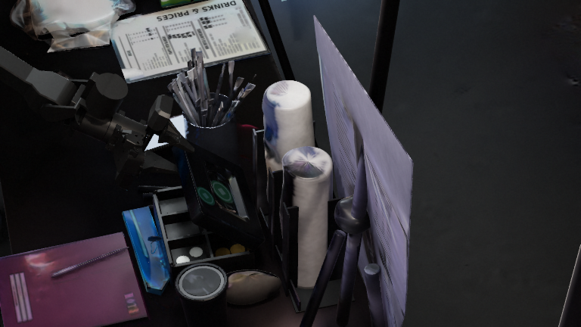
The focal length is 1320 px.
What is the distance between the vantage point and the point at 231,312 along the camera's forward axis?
2.34 meters

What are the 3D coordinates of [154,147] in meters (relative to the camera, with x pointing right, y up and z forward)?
(-0.267, 0.032, 2.596)

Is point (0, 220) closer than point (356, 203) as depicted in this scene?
No

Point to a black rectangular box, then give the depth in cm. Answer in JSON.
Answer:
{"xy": [210, 188], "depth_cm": 233.2}

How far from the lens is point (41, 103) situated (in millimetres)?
2262

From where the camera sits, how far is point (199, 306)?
87.69 inches

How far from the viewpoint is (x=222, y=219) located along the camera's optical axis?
2.28 metres

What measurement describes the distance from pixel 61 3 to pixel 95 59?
0.16 m

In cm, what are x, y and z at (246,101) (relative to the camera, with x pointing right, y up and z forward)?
(-9.2, 12.9, 273.3)

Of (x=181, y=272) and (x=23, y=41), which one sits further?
(x=23, y=41)

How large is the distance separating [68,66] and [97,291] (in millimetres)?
636

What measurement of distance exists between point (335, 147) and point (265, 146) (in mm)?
187

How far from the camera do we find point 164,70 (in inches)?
110.05

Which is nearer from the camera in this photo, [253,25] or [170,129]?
[170,129]

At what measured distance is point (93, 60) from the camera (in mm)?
2818

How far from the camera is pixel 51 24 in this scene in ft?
9.28

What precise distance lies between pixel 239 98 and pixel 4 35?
2.354 ft

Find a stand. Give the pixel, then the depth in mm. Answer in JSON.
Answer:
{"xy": [381, 264], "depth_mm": 2052}

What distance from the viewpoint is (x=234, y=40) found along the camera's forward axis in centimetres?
286.5
